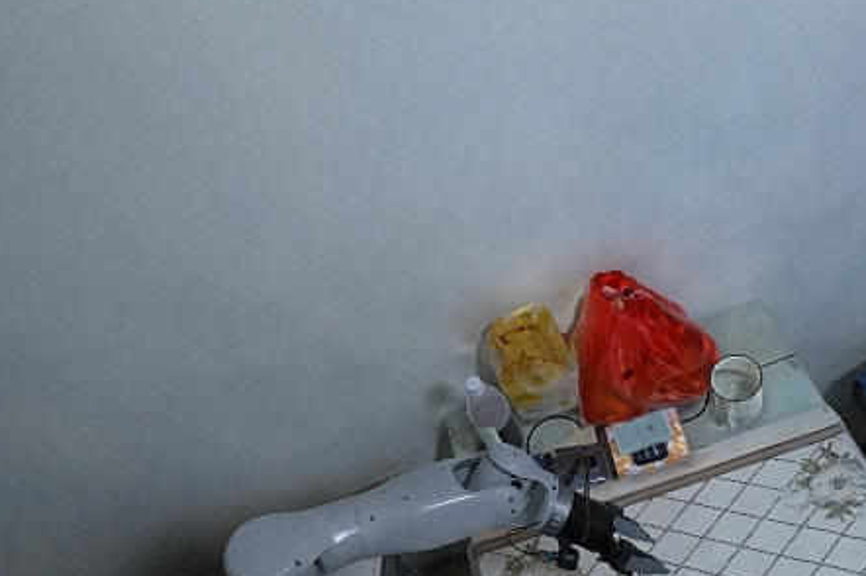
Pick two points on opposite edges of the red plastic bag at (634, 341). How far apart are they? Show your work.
Actual size ~ 24.5 cm
Opposite edges: (572, 355), (701, 328)
Size in the image = sqrt((701 - 572)**2 + (355 - 328)**2) = 132 px
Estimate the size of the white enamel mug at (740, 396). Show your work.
Actual size ~ 12.4 cm
Opposite edges: (728, 355), (748, 421)
Size in the image = sqrt((748 - 728)**2 + (421 - 355)**2) = 69 px
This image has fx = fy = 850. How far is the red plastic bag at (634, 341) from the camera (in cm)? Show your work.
Distance from the camera = focal length * actual size / size in the image = 850 * 24.5 / 132 = 157.8 cm
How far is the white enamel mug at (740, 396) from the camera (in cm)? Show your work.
Distance from the camera = focal length * actual size / size in the image = 850 * 12.4 / 69 = 152.8 cm
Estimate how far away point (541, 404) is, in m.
1.657
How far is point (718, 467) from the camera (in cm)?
153.5
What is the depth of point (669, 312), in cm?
153.5
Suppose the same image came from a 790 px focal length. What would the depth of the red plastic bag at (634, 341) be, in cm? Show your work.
Distance from the camera = focal length * actual size / size in the image = 790 * 24.5 / 132 = 146.6 cm
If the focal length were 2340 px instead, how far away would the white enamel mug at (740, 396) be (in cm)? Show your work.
Distance from the camera = focal length * actual size / size in the image = 2340 * 12.4 / 69 = 420.5 cm
